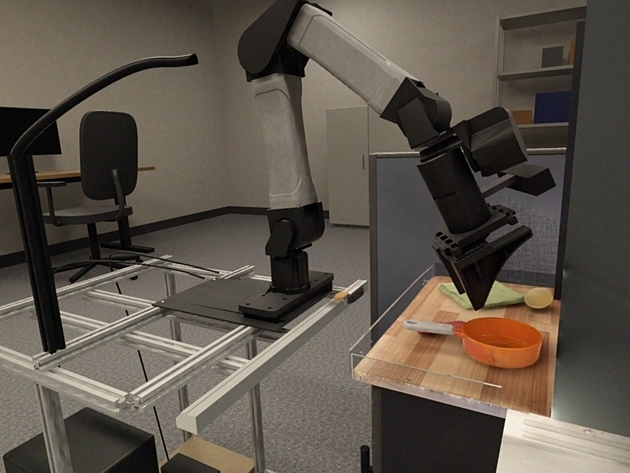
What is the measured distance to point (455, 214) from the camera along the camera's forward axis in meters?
0.533

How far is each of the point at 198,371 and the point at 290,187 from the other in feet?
0.938

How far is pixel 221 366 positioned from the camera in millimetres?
579

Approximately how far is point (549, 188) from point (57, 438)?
2.392 feet

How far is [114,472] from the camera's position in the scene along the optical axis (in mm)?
709

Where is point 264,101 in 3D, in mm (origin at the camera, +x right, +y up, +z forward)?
(-76, 200, 633)

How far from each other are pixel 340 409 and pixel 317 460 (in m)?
0.241

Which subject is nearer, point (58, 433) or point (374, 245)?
point (58, 433)

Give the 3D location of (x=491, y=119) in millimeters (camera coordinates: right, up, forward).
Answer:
(201, 134, 485)

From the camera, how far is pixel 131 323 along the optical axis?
0.670m

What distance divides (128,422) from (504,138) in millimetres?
1413

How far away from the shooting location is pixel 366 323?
6.788 feet

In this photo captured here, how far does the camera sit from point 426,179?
1.759 feet

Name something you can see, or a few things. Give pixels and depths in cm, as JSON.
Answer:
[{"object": "orange pan", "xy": [506, 334], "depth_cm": 55.5}, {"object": "yellow potato", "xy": [534, 296], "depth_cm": 63.7}]

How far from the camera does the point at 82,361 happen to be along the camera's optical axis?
5.894 ft

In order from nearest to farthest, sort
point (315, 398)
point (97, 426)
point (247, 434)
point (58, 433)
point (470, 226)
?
point (470, 226)
point (58, 433)
point (97, 426)
point (247, 434)
point (315, 398)

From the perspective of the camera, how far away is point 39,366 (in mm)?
557

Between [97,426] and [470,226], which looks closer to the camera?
[470,226]
